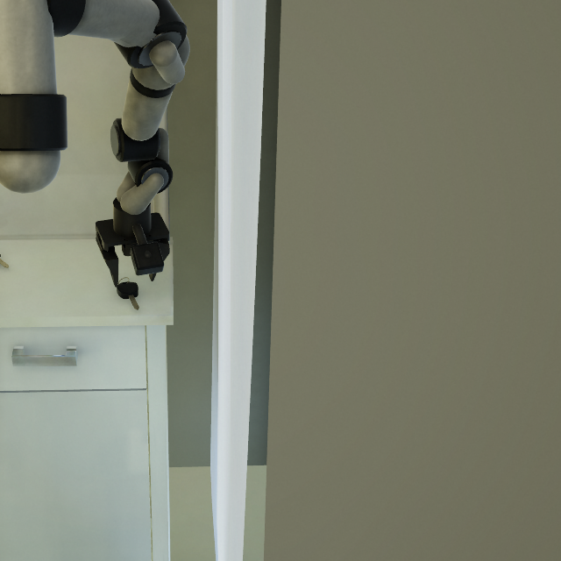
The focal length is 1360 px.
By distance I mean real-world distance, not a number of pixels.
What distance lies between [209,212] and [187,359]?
35.6 cm

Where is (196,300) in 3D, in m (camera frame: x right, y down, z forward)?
(-0.170, 0.040, 2.769)

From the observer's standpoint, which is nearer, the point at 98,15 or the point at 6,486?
the point at 98,15

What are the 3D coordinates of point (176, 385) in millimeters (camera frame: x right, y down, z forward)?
(-220, 221, 2881)

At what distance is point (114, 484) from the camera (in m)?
2.301

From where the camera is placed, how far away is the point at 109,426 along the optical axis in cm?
223.5

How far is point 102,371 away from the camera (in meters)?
2.174

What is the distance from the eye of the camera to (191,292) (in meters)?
2.758

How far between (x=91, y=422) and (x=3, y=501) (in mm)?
229

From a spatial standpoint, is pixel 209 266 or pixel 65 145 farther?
pixel 209 266

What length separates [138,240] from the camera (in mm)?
2023

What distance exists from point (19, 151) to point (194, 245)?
1215mm

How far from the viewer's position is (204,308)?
278.1cm

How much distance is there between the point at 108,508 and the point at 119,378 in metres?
0.278

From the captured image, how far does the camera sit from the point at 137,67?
1741 millimetres

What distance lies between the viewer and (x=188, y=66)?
8.182ft

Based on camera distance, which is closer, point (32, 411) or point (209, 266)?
point (32, 411)
